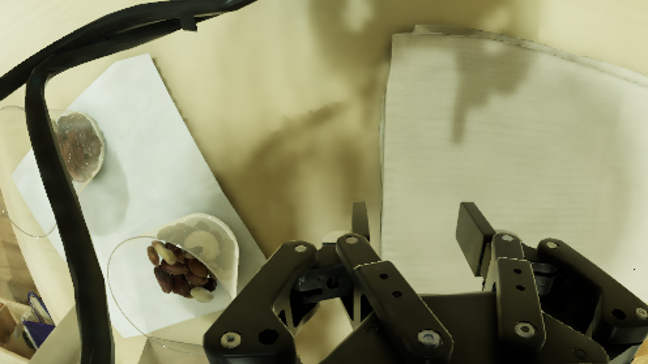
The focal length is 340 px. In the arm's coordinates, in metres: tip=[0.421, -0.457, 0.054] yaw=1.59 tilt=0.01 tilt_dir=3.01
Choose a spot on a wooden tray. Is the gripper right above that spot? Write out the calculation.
Wooden tray: at (647, 352)
Going straight down, the gripper lands at: (400, 186)
Gap right in the picture: about 0.335 m
Gap up in the picture: about -0.201 m
Picture right, in the arm's axes = (cos(yaw), sin(yaw)) = (cos(1.59), sin(1.59)) = (-0.019, 1.000)
Picture up, in the arm's axes = (-sin(yaw), cos(yaw)) = (-1.000, -0.019)
Move = gap right * picture right + gap up * picture up = 0.335 * (-0.019, 1.000) + (-0.201) * (-1.000, -0.019) = (0.195, 0.339) m
Target = tip + move = (0.421, -0.457) + (0.195, 0.339) = (0.616, -0.118) m
Length of the move = sqrt(0.195^2 + 0.339^2) = 0.391 m
Lined up (within 0.02 m)? 0.391 >= 0.02, so no
